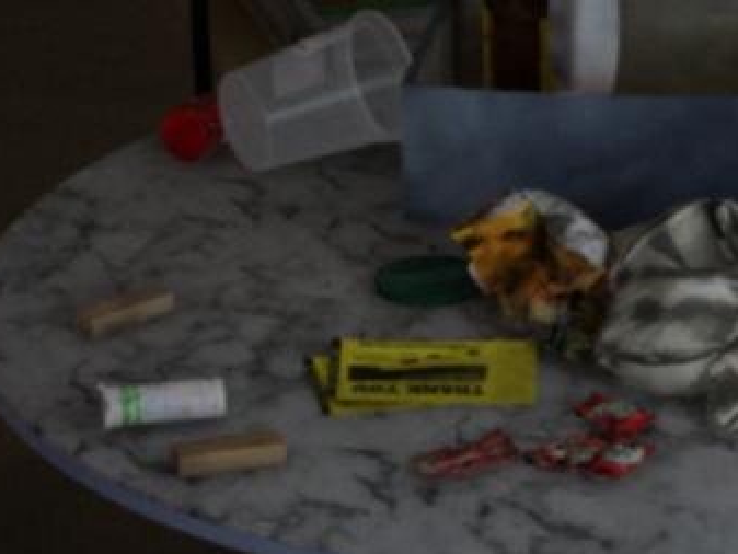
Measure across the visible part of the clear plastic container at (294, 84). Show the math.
Actual span ≈ 9.6 cm
Edges: (305, 39), (329, 152)
Apparent span = √((329 - 305)² + (152 - 39)²) = 116 px
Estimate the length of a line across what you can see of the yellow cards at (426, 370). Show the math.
Actual span ≈ 14.9 cm
Edges: (330, 370), (536, 372)
Apparent span = √((536 - 330)² + (372 - 370)²) = 206 px
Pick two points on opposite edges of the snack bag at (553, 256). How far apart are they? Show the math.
Actual span ≈ 9.9 cm
Edges: (499, 310), (591, 219)
Apparent span = √((591 - 499)² + (310 - 219)²) = 129 px
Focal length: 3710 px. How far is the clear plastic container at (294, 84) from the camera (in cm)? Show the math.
Distance from the camera = focal length · actual span / apparent span = 3710 · 9.6 / 116 = 307.0 cm
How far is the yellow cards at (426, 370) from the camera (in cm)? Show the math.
Distance from the camera = focal length · actual span / apparent span = 3710 · 14.9 / 206 = 268.3 cm
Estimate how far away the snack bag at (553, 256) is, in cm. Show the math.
Distance from the camera = focal length · actual span / apparent span = 3710 · 9.9 / 129 = 284.7 cm
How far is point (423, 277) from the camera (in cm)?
284.9
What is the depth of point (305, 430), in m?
2.612
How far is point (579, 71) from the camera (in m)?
2.980
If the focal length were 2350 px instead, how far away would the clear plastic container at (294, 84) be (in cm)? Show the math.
Distance from the camera = focal length · actual span / apparent span = 2350 · 9.6 / 116 = 194.5 cm
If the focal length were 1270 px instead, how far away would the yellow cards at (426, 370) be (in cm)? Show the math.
Distance from the camera = focal length · actual span / apparent span = 1270 · 14.9 / 206 = 91.9 cm
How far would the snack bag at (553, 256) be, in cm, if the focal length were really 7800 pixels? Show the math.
Distance from the camera = focal length · actual span / apparent span = 7800 · 9.9 / 129 = 598.6 cm
